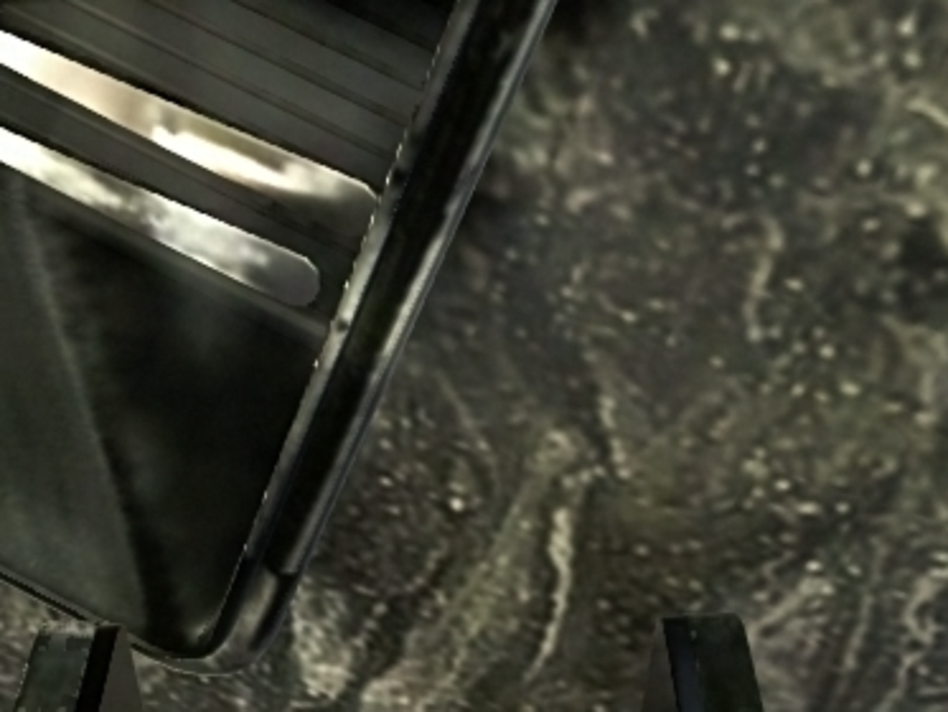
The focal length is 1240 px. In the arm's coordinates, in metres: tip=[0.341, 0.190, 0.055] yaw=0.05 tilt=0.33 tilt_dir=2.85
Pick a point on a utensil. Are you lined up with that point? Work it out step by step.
Utensil: at (311, 181)
Where the gripper would land: (641, 92)
Gap right in the image ≈ -0.059 m
Gap up in the image ≈ -0.024 m
Image right, in the arm's axes = (cos(yaw), sin(yaw)) = (cos(0.05), sin(0.05)) = (0.999, 0.050)
Image up, in the arm's axes = (-sin(yaw), cos(yaw)) = (-0.050, 0.999)
Move = gap right * image right + gap up * image up = -0.059 * (0.999, 0.050) + (-0.024) * (-0.050, 0.999) = (-0.058, -0.027) m
Target = tip + move = (0.341, 0.190) + (-0.058, -0.027) = (0.283, 0.163) m
Distance to move = sqrt((-0.058)^2 + (-0.027)^2) = 0.064 m
Lined up (within 0.02 m)? 0.064 >= 0.02, so no
